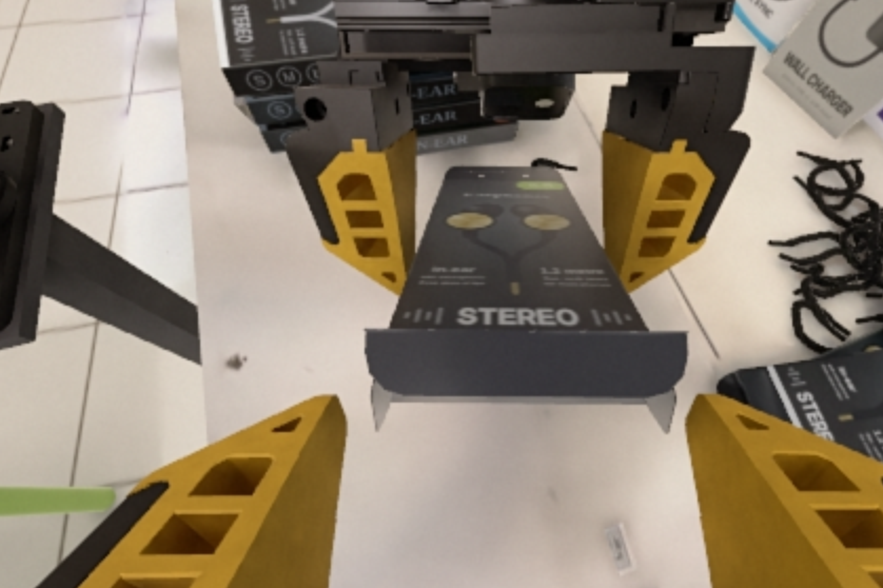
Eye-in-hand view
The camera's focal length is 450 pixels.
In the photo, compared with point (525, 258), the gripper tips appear lower.
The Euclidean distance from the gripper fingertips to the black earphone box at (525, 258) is 6.7 cm.
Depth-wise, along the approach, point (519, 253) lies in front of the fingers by 7.0 cm.
